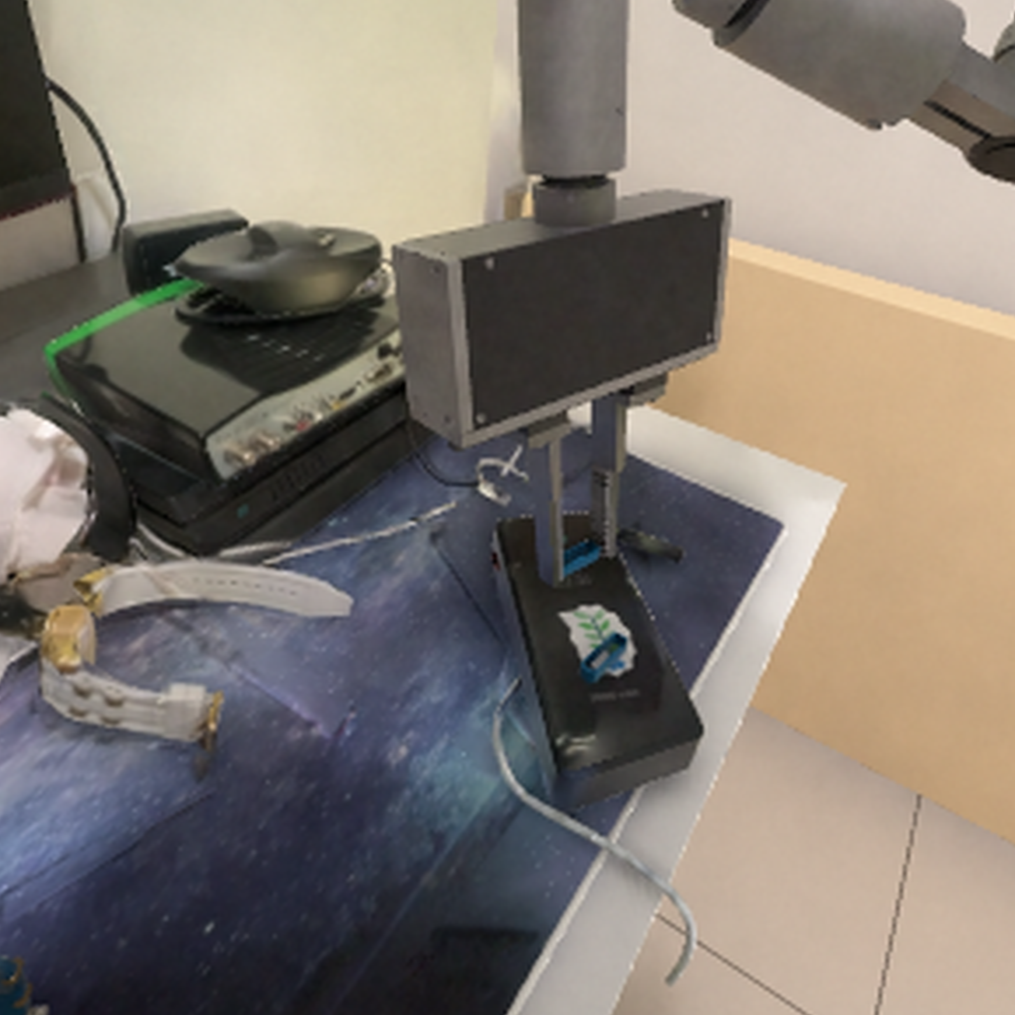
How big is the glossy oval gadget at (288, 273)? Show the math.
Physical span ≈ 13.0 cm
Opposite edges: (175, 273), (385, 273)
Span in the image = 385 − 175 = 210 px
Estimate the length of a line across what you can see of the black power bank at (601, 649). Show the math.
Physical span ≈ 7.7 cm
Opposite edges: (518, 669), (661, 635)
Span in the image = √((661 − 518)² + (669 − 635)²) = 147 px
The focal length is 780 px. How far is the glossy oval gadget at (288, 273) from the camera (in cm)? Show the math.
Depth = focal length × physical span / span in the image = 780 × 13.0 / 210 = 48.3 cm
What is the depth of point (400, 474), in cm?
54.8
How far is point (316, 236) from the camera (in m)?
0.513
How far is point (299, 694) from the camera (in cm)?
39.8
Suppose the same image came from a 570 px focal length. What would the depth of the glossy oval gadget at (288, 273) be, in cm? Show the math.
Depth = focal length × physical span / span in the image = 570 × 13.0 / 210 = 35.3 cm
